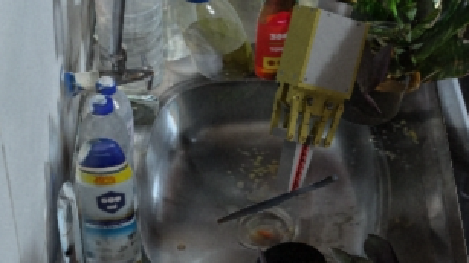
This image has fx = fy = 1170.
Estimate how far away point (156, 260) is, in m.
1.686
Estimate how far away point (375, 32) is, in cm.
171.5
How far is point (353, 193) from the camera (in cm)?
182.8
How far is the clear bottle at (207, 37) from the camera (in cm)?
179.4
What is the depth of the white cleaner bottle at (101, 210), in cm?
139.5
